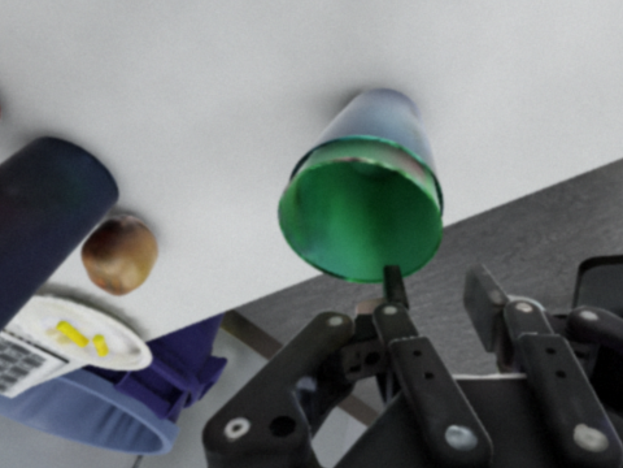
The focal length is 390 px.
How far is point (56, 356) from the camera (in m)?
0.63
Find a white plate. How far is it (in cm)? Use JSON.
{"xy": [38, 316], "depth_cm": 52.6}
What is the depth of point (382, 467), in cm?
7.9
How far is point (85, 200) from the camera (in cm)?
29.3
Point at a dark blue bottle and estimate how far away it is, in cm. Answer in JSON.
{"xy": [64, 196], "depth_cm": 27.9}
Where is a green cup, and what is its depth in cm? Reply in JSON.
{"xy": [338, 226], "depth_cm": 23.2}
